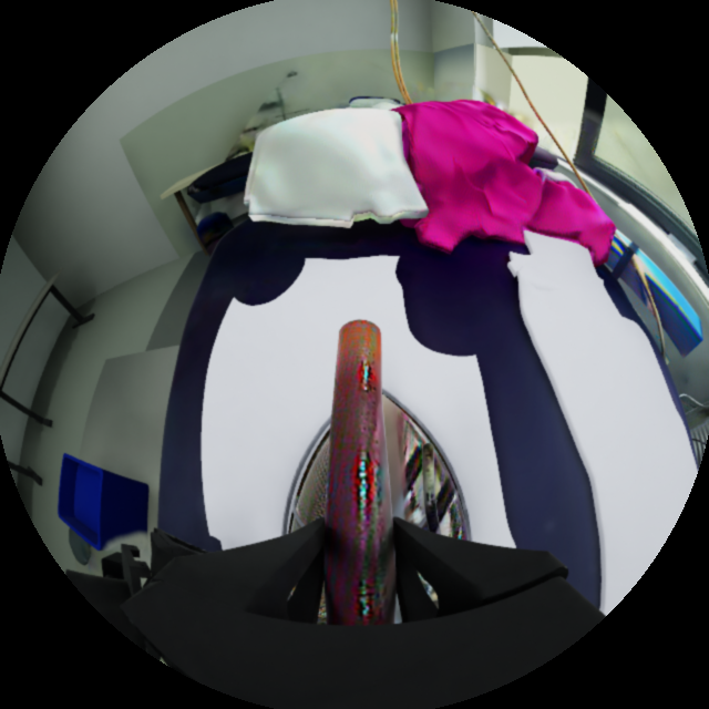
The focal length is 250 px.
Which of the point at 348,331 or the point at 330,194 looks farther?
the point at 330,194

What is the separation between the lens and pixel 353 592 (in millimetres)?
57

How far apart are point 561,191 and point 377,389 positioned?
49.9 centimetres

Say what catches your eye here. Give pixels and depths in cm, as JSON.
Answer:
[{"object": "blue crate", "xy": [116, 507], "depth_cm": 58.7}]

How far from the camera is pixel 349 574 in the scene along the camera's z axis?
0.061m

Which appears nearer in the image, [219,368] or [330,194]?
[219,368]

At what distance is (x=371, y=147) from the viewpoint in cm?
27.8

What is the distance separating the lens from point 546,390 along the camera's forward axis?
20.1cm

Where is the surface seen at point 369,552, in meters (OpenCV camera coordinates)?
(0.005, 0.067, 0.066)

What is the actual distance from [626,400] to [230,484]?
43.3cm

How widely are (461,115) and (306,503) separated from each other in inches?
22.34

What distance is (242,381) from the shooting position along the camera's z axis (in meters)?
0.235

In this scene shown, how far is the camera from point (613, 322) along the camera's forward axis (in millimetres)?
221

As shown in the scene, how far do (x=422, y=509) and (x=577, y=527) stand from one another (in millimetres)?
180

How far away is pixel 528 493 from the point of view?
6.06 inches

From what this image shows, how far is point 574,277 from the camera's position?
0.882ft

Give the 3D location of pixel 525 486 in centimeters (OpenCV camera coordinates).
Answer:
(14.6, 11.3, 15.8)

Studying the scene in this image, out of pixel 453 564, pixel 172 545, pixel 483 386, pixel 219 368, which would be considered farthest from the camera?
pixel 219 368
